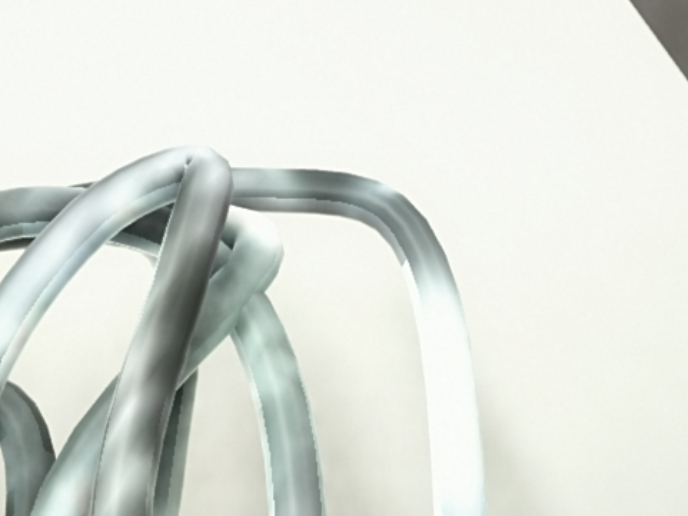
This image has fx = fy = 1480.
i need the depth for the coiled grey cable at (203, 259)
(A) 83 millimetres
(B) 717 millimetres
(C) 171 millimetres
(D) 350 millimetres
C
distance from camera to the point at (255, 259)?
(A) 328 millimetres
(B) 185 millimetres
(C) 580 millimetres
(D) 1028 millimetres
B
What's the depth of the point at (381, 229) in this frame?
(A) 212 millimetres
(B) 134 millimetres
A
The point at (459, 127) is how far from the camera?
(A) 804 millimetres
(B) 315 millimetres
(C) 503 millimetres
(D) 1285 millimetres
B
